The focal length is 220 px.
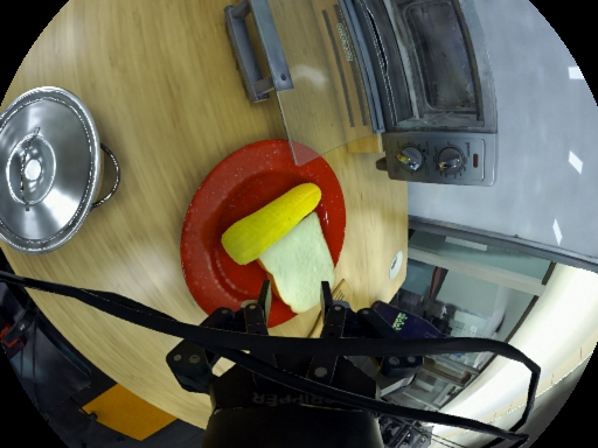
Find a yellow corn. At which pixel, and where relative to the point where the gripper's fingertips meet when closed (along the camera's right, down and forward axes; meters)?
(238, 244), offset (-0.058, -0.037, 0.030)

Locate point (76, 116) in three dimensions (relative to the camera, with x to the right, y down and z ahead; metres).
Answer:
(-0.157, -0.076, 0.085)

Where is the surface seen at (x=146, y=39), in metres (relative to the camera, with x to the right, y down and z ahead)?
(-0.155, -0.188, 0.129)

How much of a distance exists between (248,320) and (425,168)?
303mm

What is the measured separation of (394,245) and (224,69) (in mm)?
575

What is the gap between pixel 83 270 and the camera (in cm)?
14.2

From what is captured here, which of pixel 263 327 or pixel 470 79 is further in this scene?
pixel 470 79

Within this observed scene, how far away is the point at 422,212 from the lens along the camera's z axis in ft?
2.117

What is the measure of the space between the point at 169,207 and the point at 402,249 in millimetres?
641

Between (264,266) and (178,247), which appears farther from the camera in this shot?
(264,266)

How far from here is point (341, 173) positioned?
36.5 cm

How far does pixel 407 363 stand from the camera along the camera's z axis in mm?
87

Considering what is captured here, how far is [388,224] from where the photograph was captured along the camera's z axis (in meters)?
0.529

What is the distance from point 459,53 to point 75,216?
2.063ft

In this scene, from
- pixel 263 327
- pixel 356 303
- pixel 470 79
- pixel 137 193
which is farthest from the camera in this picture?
pixel 356 303

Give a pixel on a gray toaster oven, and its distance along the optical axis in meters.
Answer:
[393,44], 0.288 meters

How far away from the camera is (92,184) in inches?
4.12

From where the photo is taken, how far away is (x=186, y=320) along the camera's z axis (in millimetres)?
230

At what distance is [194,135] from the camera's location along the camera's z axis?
7.83 inches
